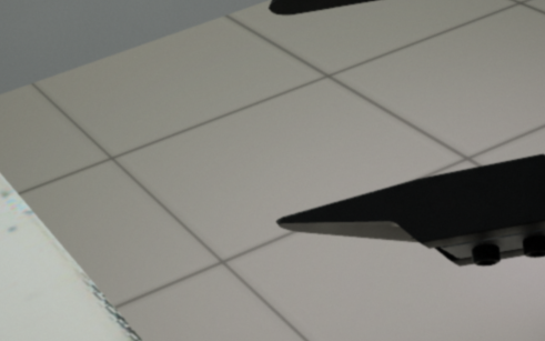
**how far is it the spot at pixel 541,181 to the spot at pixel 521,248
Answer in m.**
0.019 m.

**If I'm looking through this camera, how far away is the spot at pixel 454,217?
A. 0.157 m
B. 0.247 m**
B

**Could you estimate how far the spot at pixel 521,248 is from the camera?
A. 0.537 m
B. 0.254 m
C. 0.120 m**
B

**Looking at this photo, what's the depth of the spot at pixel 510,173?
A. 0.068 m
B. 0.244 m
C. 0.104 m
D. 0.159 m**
B

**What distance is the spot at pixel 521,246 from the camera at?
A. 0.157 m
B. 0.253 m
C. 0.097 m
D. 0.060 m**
B

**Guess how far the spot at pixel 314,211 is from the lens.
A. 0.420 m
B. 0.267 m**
B

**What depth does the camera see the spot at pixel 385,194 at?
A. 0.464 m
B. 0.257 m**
B

